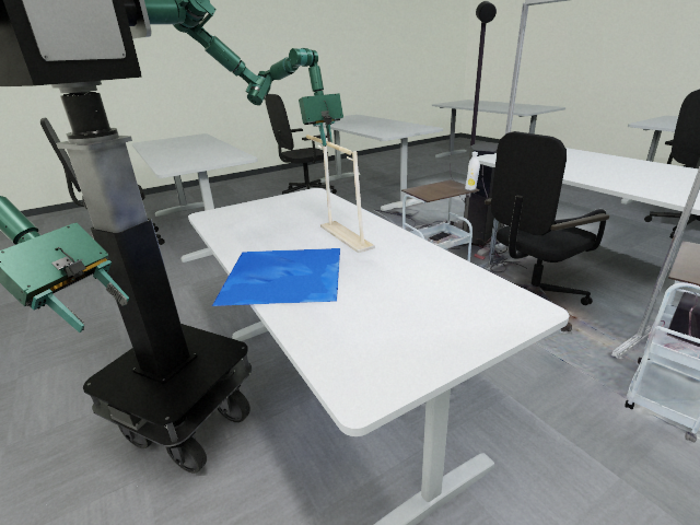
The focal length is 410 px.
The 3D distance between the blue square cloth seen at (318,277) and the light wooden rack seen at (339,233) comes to thirty-seven centimetres.
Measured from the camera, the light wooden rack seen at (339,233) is one hundred seventy-six centimetres away.
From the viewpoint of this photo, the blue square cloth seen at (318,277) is one hundred forty-four centimetres away.
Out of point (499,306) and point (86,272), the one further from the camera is point (499,306).
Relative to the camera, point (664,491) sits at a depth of one hundred forty-seven centimetres.
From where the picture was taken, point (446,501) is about one hundred forty-six centimetres away.
